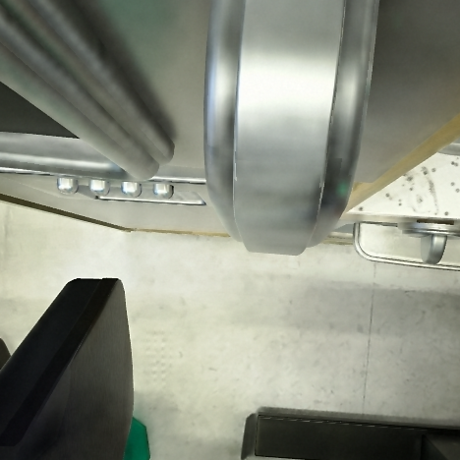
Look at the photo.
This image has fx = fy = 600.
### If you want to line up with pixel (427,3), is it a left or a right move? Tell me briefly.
With the gripper as reference, pixel (427,3) sits to the right.

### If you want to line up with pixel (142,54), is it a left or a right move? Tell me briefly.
With the gripper as reference, pixel (142,54) sits to the left.

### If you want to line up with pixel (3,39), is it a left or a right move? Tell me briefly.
With the gripper as reference, pixel (3,39) sits to the left.

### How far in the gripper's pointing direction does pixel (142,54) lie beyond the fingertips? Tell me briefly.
The approach depth from the fingertips to pixel (142,54) is about 4.5 cm.

